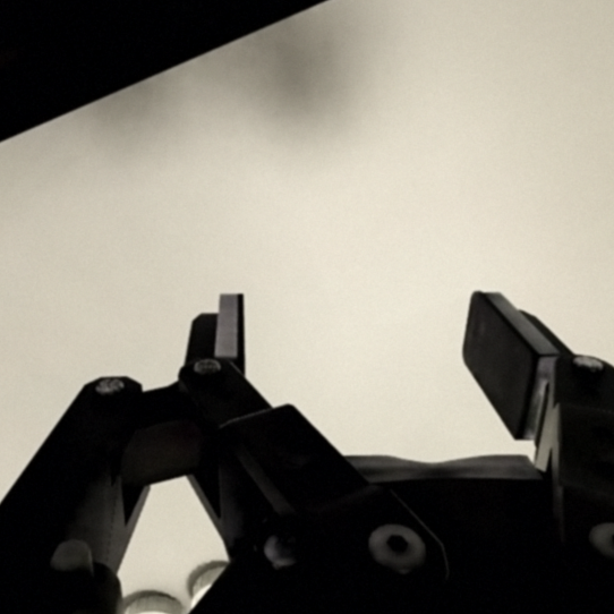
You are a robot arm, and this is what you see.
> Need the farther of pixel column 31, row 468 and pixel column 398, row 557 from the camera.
Pixel column 31, row 468 is further.
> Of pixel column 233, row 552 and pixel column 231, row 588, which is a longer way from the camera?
Pixel column 233, row 552 lies farther out.
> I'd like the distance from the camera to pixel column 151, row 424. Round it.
Roughly 11 centimeters.
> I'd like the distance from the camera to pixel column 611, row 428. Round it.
The camera is 10 centimeters from pixel column 611, row 428.
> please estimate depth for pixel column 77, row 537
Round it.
Estimated at 8 centimeters.
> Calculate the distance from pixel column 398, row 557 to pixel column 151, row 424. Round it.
My estimate is 6 centimeters.
